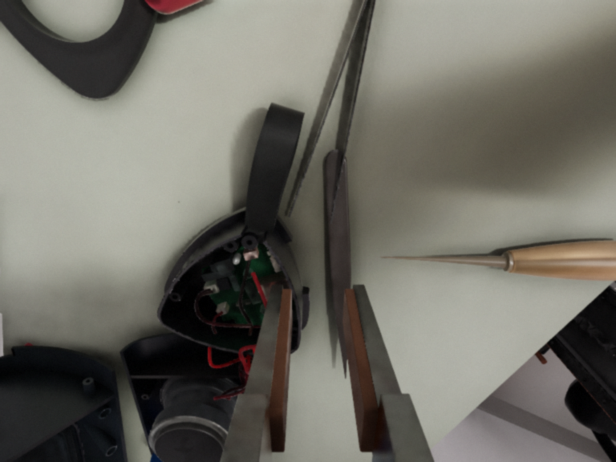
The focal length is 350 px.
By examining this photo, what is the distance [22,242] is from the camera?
16.9 centimetres

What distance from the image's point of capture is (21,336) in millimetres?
195

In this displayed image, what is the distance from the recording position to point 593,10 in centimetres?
12.8

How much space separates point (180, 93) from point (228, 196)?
0.046 m

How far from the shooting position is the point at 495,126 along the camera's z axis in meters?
0.146

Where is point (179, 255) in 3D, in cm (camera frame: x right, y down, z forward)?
(-6.4, 1.2, 17.2)

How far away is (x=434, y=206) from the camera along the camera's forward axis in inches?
6.35

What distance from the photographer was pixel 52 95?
5.54 inches

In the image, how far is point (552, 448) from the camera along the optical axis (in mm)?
1229

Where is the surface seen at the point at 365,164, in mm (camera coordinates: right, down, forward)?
(25, -29, 153)

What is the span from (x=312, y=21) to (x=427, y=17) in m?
0.043

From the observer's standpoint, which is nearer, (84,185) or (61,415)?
(84,185)

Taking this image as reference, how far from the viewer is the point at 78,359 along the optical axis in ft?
0.646

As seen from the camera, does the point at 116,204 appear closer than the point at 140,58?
No

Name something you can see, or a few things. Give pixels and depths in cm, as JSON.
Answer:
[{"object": "wooden handled awl", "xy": [588, 256], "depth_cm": 15.6}, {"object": "black triangular ring", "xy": [73, 67], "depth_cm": 13.0}]

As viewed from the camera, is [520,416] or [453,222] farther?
[520,416]

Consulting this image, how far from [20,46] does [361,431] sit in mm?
178

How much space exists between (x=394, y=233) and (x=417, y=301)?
4.4 cm
